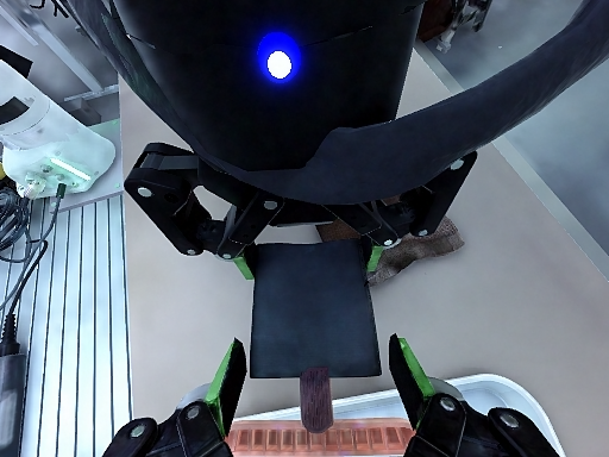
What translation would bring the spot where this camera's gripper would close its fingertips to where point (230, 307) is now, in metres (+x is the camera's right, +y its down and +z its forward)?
(-0.106, 0.034, 0.164)

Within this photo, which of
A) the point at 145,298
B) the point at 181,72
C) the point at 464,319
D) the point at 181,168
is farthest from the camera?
the point at 145,298

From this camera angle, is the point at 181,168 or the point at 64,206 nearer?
the point at 181,168

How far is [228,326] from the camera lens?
307 mm

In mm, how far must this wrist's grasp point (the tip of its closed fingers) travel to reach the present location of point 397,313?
189

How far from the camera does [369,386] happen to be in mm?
274

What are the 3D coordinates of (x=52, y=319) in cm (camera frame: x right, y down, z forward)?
(-49.2, 17.8, 46.6)

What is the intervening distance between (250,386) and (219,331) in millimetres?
74

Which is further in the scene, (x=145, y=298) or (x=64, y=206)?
(x=64, y=206)

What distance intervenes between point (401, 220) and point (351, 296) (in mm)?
60

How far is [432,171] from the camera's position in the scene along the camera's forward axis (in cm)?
6.7

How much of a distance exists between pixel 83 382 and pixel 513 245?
0.727 meters

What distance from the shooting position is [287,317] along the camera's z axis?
0.519ft

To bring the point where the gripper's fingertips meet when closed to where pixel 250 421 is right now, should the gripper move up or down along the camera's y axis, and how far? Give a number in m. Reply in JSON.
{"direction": "down", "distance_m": 0.046}

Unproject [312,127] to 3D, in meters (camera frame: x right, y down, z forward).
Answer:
(0.002, -0.023, 0.054)

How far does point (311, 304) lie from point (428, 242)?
232 millimetres

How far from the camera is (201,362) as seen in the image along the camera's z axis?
0.293 meters

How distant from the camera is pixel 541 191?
131.9cm

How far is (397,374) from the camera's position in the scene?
124 mm

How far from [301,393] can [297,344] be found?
2.6cm

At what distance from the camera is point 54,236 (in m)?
0.536

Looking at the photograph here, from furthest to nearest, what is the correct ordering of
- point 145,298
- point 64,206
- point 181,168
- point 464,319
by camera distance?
point 64,206
point 145,298
point 464,319
point 181,168

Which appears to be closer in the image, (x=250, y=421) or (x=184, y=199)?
(x=184, y=199)

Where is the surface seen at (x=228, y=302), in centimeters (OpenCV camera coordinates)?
(-10.1, 9.9, 31.8)

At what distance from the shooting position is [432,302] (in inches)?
11.94

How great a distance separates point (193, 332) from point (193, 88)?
1.069ft

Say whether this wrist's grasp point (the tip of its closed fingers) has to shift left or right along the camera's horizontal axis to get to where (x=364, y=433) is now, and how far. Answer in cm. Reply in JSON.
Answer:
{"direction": "right", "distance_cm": 2.8}
